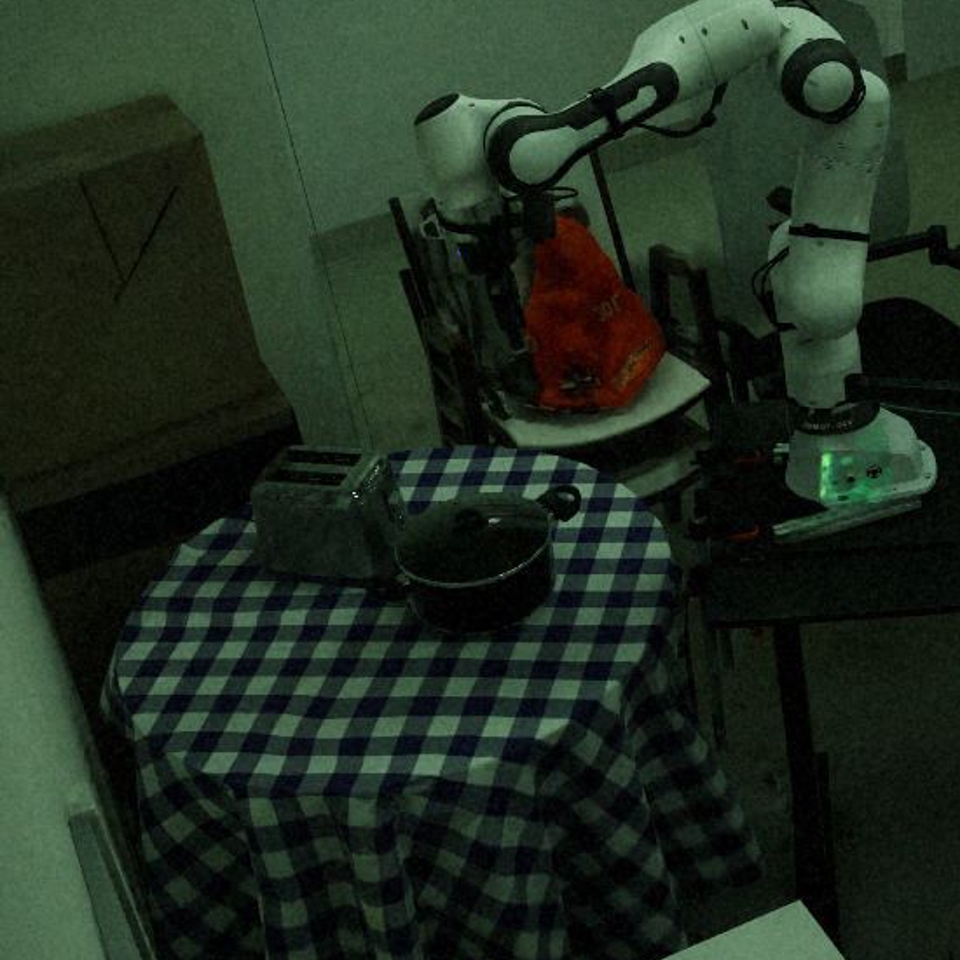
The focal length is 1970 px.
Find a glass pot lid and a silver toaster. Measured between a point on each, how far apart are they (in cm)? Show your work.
Glass pot lid: at (479, 545), depth: about 301.2 cm
Silver toaster: at (320, 538), depth: about 315.1 cm
Difference in the image plane: about 26.0 cm
Depth difference = 315.1 - 301.2 = 13.9 cm
Total distance = sqrt(difference in the image plane^2 + depth difference^2) = sqrt(26.0^2 + 13.9^2) = 29.5 cm
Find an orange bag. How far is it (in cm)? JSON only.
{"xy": [580, 344], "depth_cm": 400.0}
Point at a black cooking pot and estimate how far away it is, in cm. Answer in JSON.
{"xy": [452, 617], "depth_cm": 301.2}
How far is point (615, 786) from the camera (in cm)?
292.3
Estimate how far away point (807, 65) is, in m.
2.491
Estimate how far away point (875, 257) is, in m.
3.284
